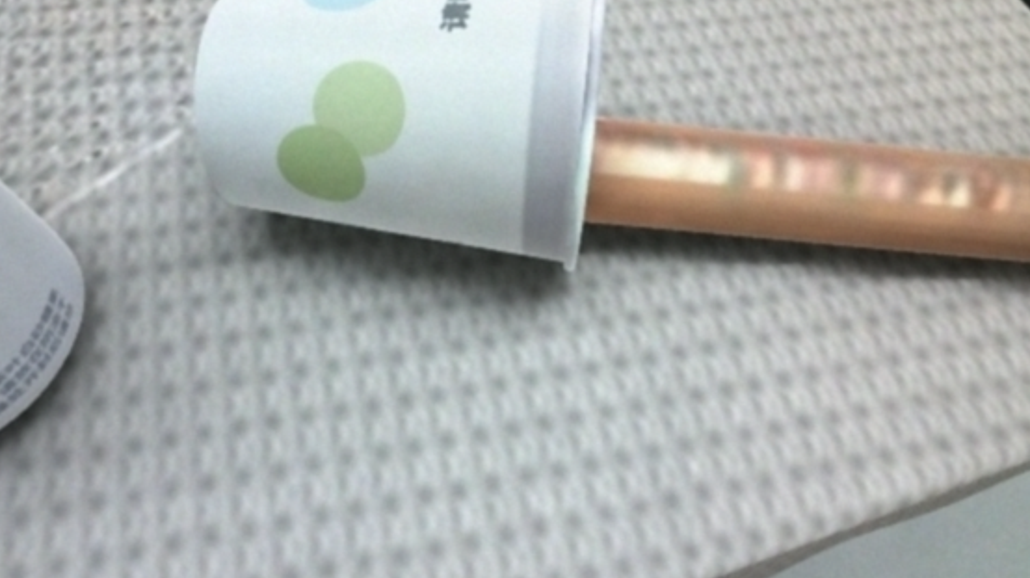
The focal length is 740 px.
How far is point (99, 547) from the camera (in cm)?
15.7
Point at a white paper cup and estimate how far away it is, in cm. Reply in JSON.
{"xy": [456, 65], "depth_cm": 15.0}
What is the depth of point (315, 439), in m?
0.171
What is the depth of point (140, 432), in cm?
16.9
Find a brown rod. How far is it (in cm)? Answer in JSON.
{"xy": [999, 207], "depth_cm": 18.4}
